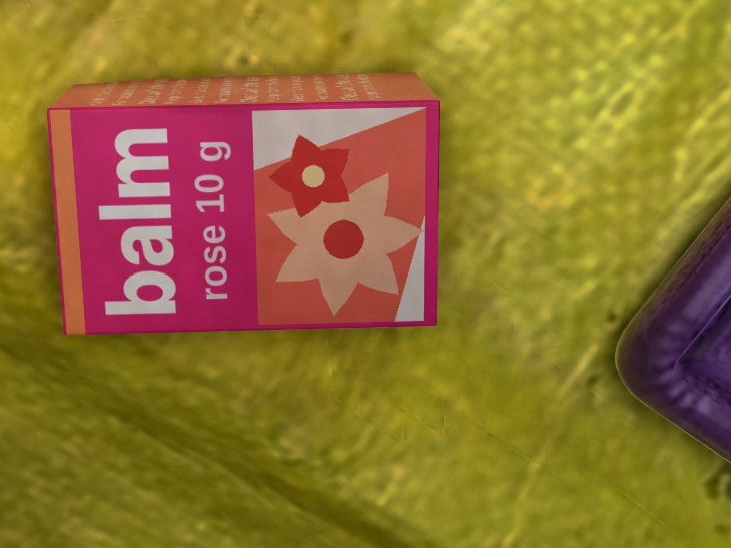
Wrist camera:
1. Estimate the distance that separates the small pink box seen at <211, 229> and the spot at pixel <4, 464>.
6.9 cm
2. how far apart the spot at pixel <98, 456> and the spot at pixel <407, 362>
5.6 cm
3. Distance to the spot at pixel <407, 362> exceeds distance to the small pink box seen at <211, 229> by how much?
3.4 cm
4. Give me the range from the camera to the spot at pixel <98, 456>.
20.9 cm
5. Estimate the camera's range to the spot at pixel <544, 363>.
21.1 cm
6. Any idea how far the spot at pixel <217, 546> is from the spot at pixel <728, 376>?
9.2 cm
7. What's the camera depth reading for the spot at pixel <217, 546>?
21.7 cm
